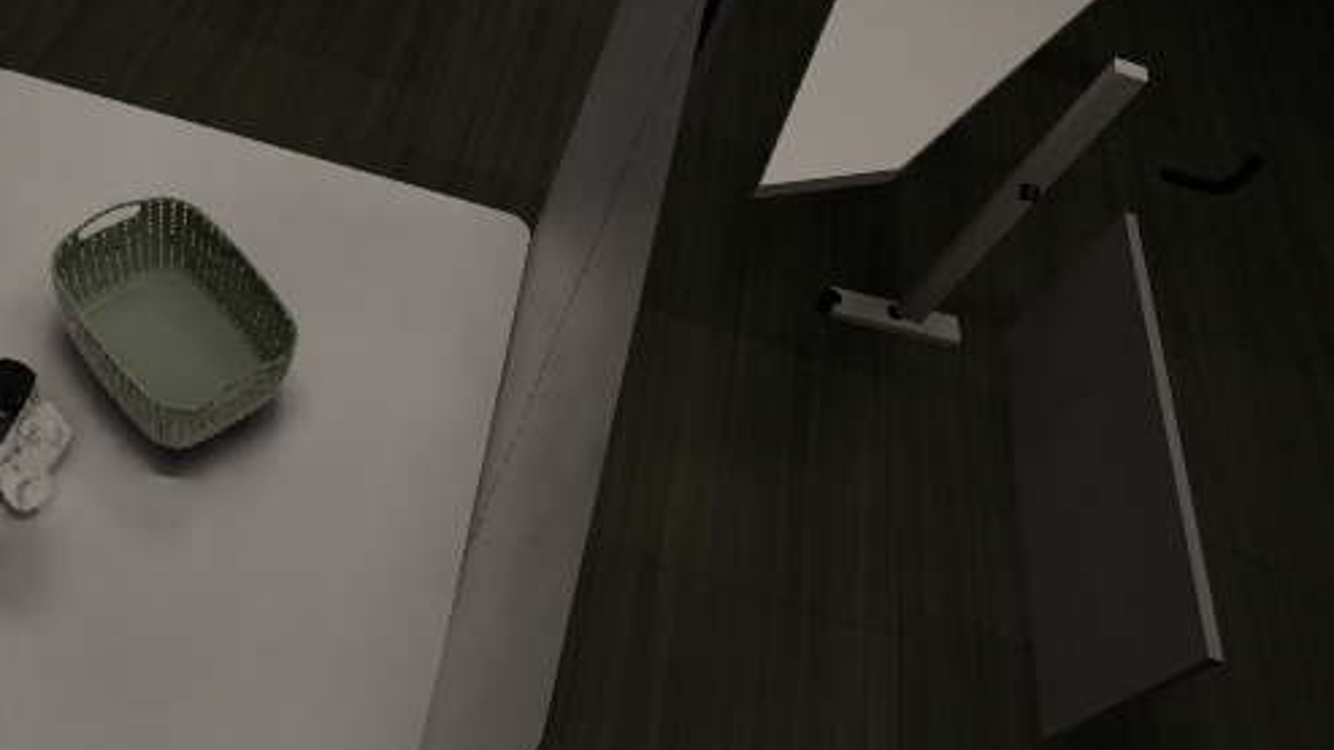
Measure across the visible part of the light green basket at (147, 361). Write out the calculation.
Physical size: about 16.2 cm
Edge pixels: (93, 370), (248, 259)
Apparent size = sqrt((248 - 93)^2 + (370 - 259)^2) = 191 px
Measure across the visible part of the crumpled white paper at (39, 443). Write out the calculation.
Physical size: about 8.1 cm
Edge pixels: (5, 497), (59, 412)
Apparent size = sqrt((59 - 5)^2 + (497 - 412)^2) = 101 px
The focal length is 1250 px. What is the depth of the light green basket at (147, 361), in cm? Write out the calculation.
Distance = focal length * physical size / apparent size = 1250 * 16.2 / 191 = 106.0 cm
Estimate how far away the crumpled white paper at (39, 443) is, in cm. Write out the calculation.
Distance = focal length * physical size / apparent size = 1250 * 8.1 / 101 = 100.2 cm
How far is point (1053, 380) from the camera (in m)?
2.200
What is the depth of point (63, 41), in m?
2.368
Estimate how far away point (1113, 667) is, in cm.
180.1
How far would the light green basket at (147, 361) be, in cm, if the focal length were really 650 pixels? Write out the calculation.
Distance = focal length * physical size / apparent size = 650 * 16.2 / 191 = 55.1 cm
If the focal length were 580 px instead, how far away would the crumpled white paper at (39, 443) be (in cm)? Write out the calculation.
Distance = focal length * physical size / apparent size = 580 * 8.1 / 101 = 46.5 cm
